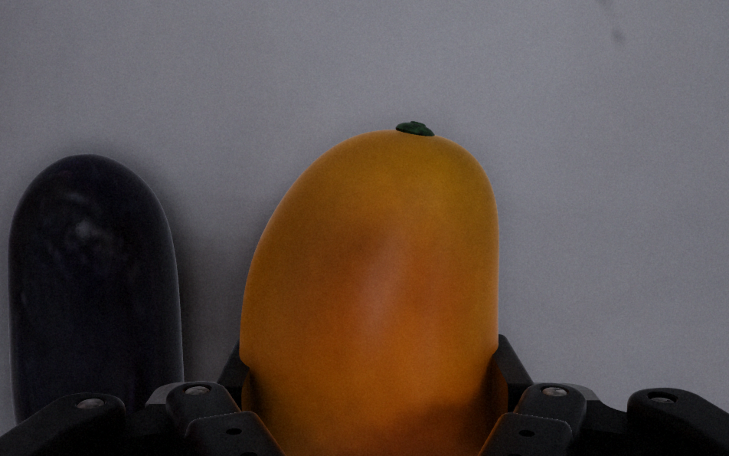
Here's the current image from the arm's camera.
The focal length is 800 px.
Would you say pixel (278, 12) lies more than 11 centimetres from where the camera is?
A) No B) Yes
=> B
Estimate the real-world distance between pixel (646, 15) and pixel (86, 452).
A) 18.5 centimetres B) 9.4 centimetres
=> A
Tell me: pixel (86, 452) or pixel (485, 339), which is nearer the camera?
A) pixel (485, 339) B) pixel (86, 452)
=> B
